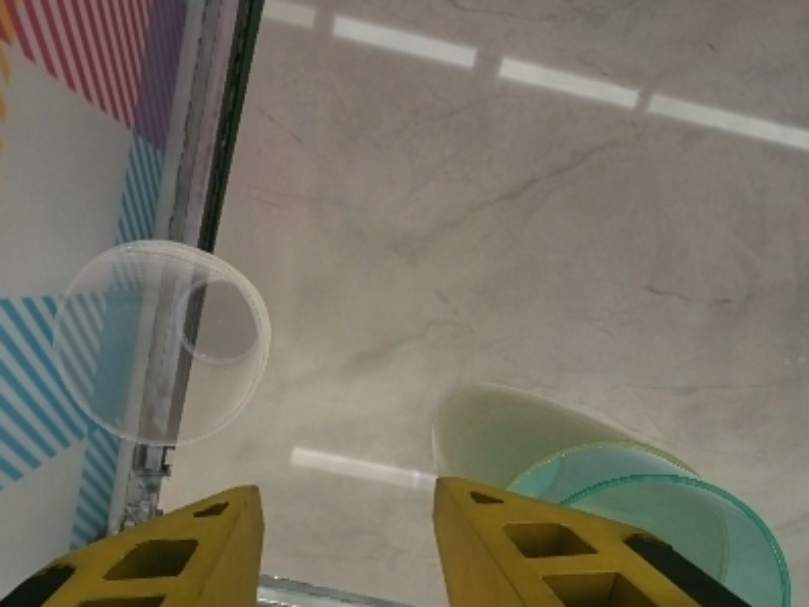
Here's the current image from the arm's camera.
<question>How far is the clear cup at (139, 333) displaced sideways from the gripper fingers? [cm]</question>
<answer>Left: 9.3 cm.</answer>
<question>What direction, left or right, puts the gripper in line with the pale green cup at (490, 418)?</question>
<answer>Right.</answer>
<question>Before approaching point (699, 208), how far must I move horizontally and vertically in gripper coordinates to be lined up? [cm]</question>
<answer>Right: 19.3 cm, then up: 3.4 cm.</answer>
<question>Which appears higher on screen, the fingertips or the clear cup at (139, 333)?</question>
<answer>The clear cup at (139, 333).</answer>
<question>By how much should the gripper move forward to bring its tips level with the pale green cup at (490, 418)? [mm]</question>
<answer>69 mm.</answer>
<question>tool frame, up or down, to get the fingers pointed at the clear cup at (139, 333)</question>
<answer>Down.</answer>
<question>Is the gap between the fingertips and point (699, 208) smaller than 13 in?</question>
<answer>Yes.</answer>
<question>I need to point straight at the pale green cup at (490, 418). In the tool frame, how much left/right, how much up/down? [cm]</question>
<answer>Right: 5.9 cm, then down: 3.0 cm.</answer>
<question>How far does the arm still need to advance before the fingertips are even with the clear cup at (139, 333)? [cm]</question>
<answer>11.9 cm.</answer>
